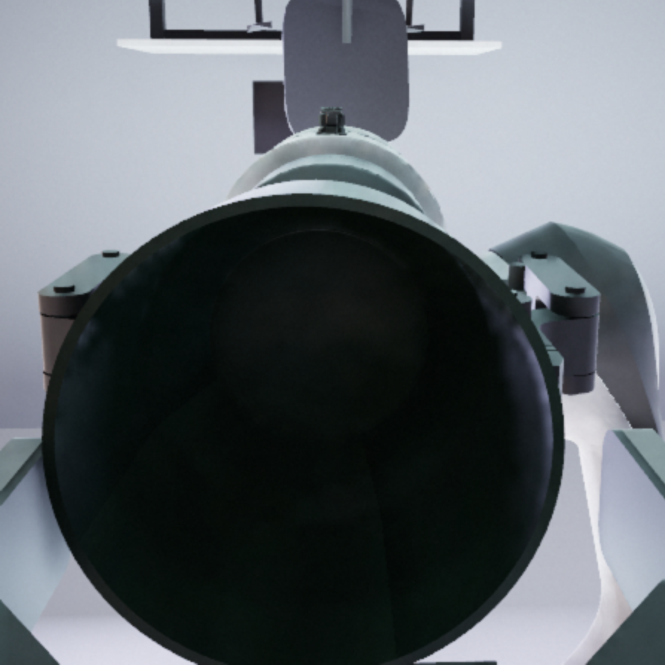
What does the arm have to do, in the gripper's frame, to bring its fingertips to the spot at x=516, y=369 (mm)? Right by 30 millimetres; up by 16 millimetres; forward by 5 millimetres
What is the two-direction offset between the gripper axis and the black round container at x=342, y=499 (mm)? Right by 1 millimetre, down by 21 millimetres
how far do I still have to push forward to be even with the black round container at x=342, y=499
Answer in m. About 0.03 metres
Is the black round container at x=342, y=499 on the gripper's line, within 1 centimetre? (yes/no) No
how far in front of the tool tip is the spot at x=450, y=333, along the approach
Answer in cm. About 4 centimetres
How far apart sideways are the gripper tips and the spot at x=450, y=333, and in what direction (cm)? Right by 2 centimetres
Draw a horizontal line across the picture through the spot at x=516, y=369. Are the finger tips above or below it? Below
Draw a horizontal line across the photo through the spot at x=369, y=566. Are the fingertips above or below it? Above
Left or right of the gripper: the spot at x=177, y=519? Left
